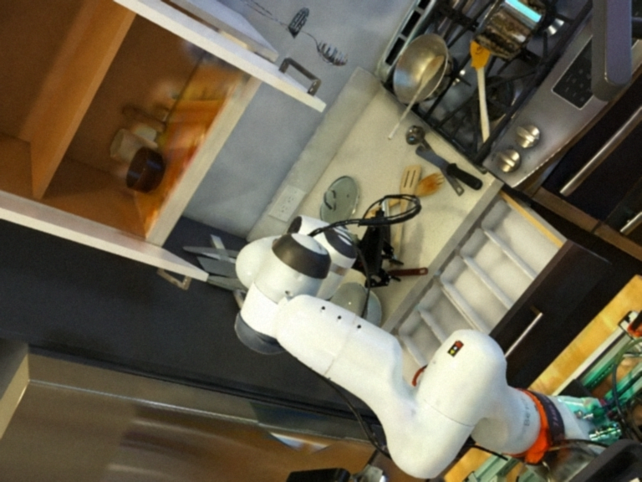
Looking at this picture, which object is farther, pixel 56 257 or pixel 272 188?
pixel 272 188

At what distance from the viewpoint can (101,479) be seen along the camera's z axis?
54.46 inches

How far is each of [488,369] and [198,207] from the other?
4.374 ft

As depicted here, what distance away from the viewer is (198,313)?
1699 millimetres

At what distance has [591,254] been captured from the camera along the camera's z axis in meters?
1.524

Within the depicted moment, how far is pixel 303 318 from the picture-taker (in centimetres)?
104.5

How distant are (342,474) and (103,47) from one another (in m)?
1.052

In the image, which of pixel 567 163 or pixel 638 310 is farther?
pixel 567 163

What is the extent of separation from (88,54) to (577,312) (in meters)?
1.598

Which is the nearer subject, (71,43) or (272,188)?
(71,43)

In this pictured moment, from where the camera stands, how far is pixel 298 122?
211.7 centimetres

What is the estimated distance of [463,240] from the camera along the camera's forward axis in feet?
6.161

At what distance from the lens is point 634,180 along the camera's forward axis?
1.773 m

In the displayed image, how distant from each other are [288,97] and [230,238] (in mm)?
495

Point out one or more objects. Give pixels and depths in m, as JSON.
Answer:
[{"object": "saucepan", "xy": [491, 33], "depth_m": 1.578}, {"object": "drawer", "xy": [537, 305], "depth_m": 1.556}, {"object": "pasta server", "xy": [332, 61], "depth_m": 1.660}, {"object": "whitish container", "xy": [125, 150], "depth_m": 1.845}, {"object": "open white cabinet door", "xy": [234, 55], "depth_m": 1.256}, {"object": "black stove grates", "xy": [509, 113], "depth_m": 1.618}]

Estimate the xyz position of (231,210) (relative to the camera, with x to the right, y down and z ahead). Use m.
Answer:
(-0.292, -0.099, 2.207)

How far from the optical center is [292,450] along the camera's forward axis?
5.206 ft

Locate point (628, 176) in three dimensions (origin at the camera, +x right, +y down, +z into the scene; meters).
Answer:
(0.795, -0.165, 1.757)
